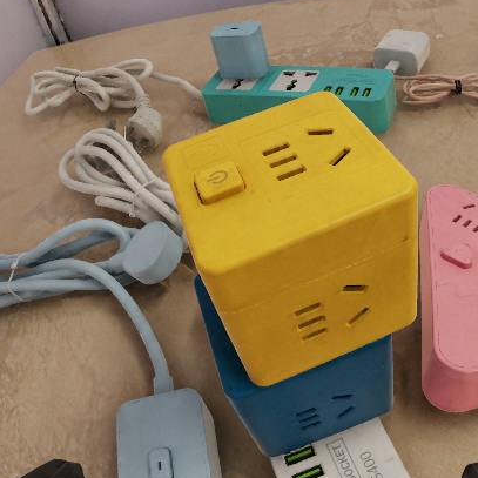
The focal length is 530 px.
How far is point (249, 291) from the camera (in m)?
0.130
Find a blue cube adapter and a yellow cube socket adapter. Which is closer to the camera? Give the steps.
Blue cube adapter: at (356, 394), depth ~ 18.7 cm
Yellow cube socket adapter: at (264, 249), depth ~ 12.4 cm
Depths: 12.4 < 18.7
Closer to the camera: yellow cube socket adapter
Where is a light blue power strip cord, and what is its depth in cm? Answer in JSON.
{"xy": [153, 349], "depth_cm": 27.4}
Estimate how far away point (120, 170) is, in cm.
36.3
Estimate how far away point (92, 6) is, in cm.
73.9
